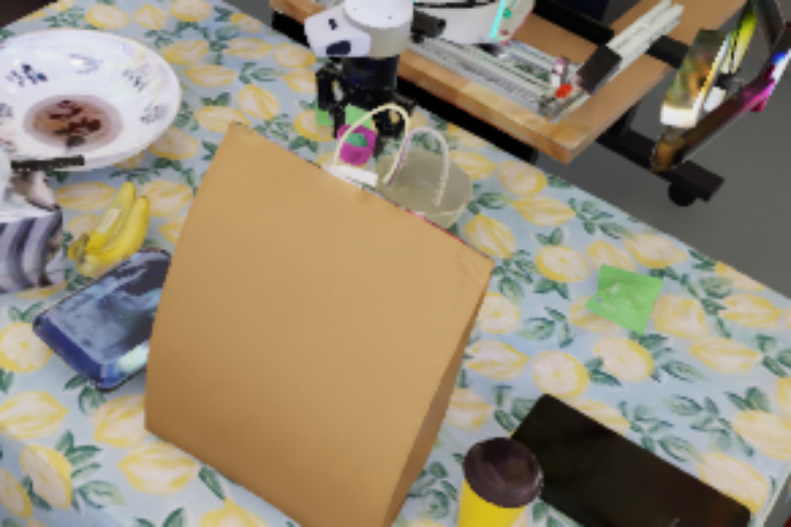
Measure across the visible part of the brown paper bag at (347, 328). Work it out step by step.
Real size ≈ 31.8 cm
Opposite edges: (168, 268), (458, 365)
Size in pixels = √((458 - 168)² + (365 - 268)²) = 306 px
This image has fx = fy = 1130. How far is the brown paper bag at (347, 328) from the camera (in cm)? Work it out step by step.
Distance = focal length × real size / size in pixels = 1130 × 31.8 / 306 = 117.4 cm
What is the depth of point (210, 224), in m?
1.181
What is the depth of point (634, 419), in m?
1.407
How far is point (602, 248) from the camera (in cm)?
164.4
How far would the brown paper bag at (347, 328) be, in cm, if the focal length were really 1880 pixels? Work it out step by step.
Distance = focal length × real size / size in pixels = 1880 × 31.8 / 306 = 195.4 cm
